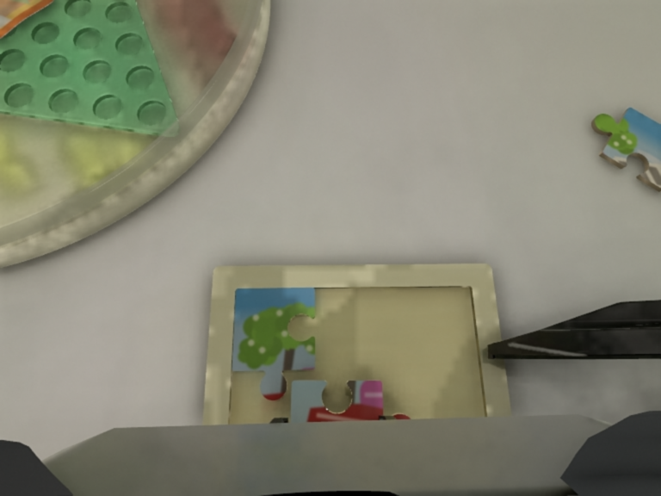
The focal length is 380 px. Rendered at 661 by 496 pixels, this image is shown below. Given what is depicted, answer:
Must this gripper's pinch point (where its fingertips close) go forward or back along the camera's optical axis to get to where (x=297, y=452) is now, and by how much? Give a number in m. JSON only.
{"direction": "back", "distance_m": 0.102}

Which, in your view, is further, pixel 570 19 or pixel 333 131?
pixel 570 19

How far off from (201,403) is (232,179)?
0.089 metres

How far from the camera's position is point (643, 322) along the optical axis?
0.360 feet

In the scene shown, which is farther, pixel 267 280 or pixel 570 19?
pixel 570 19

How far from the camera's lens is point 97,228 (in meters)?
0.151

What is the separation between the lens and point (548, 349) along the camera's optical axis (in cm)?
11.7

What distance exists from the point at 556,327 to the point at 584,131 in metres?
0.104

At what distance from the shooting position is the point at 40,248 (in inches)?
5.67

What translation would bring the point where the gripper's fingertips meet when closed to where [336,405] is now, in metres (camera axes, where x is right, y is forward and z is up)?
(0.000, 0.013, 0.000)

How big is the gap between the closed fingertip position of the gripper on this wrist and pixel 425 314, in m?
0.051

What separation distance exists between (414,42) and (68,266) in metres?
0.183

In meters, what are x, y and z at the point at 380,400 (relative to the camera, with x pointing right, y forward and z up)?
(0.016, 0.122, -0.050)

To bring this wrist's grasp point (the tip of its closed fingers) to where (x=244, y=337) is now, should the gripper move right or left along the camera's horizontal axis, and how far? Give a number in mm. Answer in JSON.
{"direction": "left", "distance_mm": 34}

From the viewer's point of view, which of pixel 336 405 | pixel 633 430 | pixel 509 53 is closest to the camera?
pixel 633 430

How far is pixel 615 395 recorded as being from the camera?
0.461ft

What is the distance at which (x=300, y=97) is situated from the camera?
172 mm

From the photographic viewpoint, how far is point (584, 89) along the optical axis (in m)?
0.178

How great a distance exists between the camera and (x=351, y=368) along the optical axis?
13.8 centimetres

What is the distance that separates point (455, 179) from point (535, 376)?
84 mm

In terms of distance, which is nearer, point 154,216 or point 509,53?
point 154,216

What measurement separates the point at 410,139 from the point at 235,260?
9.3cm

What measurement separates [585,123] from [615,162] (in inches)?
0.89

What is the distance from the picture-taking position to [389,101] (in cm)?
17.3

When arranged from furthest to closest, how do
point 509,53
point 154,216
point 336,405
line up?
point 509,53 > point 154,216 > point 336,405

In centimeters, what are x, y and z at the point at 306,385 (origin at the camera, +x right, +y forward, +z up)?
(-0.8, 12.3, -4.5)

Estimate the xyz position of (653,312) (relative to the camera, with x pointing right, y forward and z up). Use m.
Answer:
(0.094, 0.109, -0.019)
